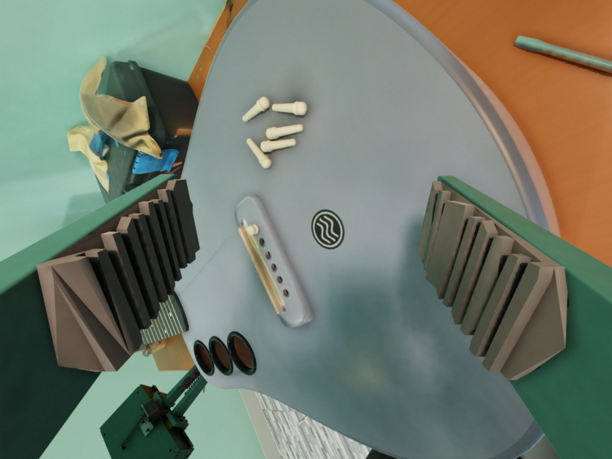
### Looking at this photo, what's the depth of the yellow cloth at pixel 77,143 in millimeters? Number only.
419

### Say the depth of the loose bridge pin at pixel 278,132. Use millimeters. Number only.
179

### How far is the loose bridge pin at pixel 278,132 located from the screwdriver at pixel 543,48 in millimeters? Number only.
159

### How much distance lies between the yellow cloth at pixel 77,143 and pixel 214,265, point to point in millimeters? Number only.
331

### Which object has the greater depth, the screwdriver at pixel 543,48 or the yellow-beige cloth at pixel 121,123?
yellow-beige cloth

